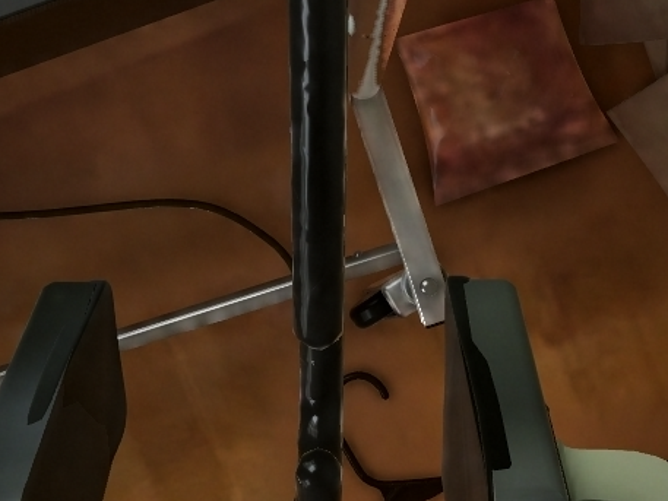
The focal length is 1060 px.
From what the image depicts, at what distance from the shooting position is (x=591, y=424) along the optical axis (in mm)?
880

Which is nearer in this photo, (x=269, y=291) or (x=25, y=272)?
(x=269, y=291)

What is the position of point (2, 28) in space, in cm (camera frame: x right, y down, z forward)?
(-13.5, -9.1, 43.1)

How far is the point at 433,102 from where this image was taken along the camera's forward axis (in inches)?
32.60

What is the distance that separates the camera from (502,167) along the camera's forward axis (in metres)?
0.85

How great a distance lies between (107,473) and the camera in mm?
121

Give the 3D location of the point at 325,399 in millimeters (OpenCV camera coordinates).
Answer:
(-1, 23, 165)

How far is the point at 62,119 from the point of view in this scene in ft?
2.86

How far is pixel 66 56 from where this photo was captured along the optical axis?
0.87 metres

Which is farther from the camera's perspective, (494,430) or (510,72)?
(510,72)

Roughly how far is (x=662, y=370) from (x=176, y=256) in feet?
1.36

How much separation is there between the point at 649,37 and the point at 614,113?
11.6cm

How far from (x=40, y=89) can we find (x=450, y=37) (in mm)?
338

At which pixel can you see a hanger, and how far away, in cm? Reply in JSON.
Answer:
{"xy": [420, 491], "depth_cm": 88.0}

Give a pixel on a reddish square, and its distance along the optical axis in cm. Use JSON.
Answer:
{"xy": [502, 83], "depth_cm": 82.3}

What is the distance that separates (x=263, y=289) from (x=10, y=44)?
32.8cm

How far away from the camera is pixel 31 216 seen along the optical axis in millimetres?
870

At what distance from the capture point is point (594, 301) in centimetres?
87.5

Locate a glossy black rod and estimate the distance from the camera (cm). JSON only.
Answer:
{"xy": [322, 270], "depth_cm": 13.5}

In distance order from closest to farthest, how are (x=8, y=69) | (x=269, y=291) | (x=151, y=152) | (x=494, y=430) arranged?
(x=494, y=430) < (x=8, y=69) < (x=269, y=291) < (x=151, y=152)
